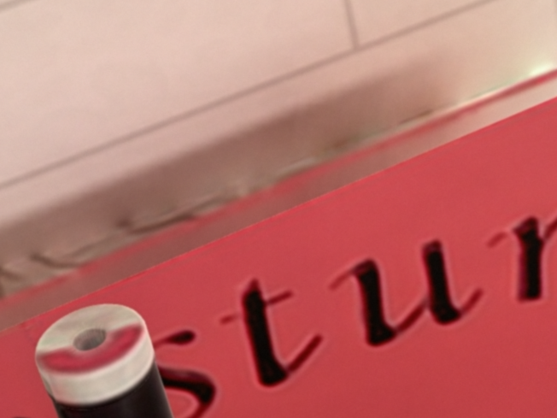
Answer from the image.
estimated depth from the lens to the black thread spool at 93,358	18.5 centimeters
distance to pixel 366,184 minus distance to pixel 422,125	-10.7 centimeters
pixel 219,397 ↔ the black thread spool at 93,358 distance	8.0 centimeters
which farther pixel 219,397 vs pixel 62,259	pixel 62,259
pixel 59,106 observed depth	37.3 centimeters
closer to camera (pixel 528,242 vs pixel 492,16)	pixel 528,242
